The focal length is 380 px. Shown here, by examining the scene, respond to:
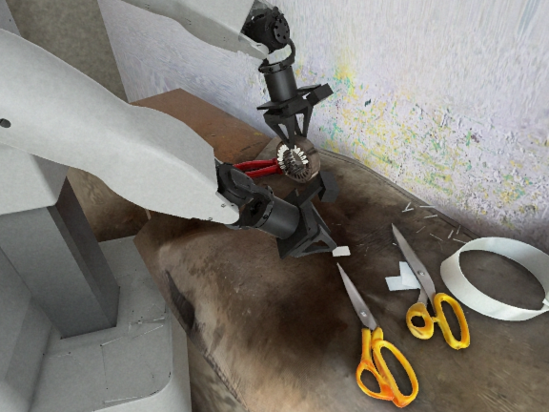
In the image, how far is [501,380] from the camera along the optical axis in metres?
0.486

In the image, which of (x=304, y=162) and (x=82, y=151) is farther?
(x=304, y=162)

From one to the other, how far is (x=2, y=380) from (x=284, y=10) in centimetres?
94.5

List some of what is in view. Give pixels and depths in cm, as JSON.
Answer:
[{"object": "toothed metallic ring", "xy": [314, 158], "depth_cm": 78.3}, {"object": "yellow scissors", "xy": [416, 270], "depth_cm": 62.6}]

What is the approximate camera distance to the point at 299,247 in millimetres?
599

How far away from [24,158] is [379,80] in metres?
0.640

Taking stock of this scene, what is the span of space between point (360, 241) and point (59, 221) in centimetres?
54.1

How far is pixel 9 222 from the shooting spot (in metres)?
0.642

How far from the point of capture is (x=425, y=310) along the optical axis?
0.558 meters

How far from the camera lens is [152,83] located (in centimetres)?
189.8

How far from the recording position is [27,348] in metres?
0.750

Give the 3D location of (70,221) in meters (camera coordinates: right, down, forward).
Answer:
(-0.382, 0.030, 0.708)

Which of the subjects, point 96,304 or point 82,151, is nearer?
point 82,151

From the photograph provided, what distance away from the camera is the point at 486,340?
0.530m

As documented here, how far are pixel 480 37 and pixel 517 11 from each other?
0.057 m

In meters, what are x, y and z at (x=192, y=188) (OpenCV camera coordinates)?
(-0.101, -0.022, 0.467)

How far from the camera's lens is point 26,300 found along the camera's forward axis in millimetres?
788

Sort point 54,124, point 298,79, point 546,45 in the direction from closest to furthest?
point 54,124 → point 546,45 → point 298,79
